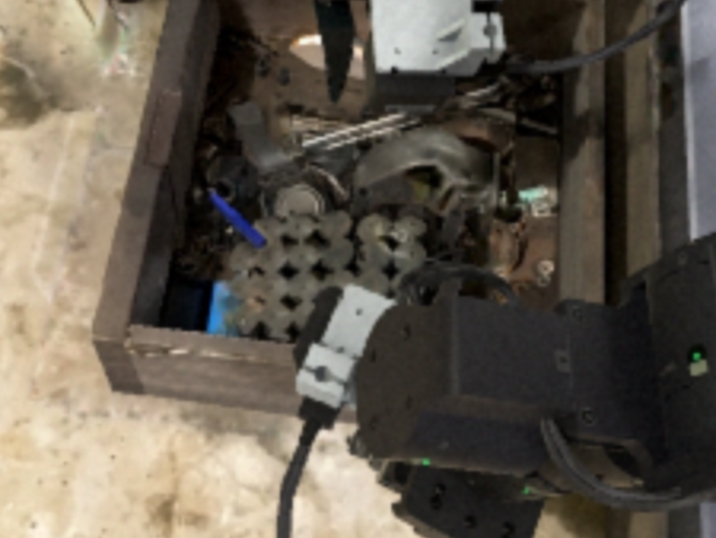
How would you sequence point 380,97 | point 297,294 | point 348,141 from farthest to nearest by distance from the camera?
1. point 348,141
2. point 297,294
3. point 380,97

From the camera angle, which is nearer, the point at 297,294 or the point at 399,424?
the point at 399,424

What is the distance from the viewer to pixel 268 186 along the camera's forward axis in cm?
82.6

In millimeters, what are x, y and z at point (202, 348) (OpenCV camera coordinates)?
(-91, 46, 711)

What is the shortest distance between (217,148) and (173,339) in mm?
199

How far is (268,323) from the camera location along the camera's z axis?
76.8cm

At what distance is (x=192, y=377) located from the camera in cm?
75.6

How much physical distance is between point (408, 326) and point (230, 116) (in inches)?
18.49

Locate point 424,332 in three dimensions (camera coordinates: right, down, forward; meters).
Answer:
(0.023, 0.022, 0.423)

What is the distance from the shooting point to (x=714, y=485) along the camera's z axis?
1.310 feet

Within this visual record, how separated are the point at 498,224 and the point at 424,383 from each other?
43.5 centimetres

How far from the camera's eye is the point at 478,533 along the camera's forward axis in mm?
535

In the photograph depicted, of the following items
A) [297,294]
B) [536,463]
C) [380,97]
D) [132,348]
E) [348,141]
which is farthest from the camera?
[348,141]

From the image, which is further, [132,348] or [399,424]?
[132,348]

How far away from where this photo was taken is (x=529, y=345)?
421 millimetres

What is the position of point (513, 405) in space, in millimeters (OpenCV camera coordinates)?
(53, 46, 413)

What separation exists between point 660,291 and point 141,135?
16.93 inches

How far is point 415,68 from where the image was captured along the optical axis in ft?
1.967

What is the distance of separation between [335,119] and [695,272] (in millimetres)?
495

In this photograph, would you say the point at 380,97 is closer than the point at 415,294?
No

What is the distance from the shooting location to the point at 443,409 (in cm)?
41.5

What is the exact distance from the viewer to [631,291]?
452 millimetres

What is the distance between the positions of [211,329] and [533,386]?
0.418 meters
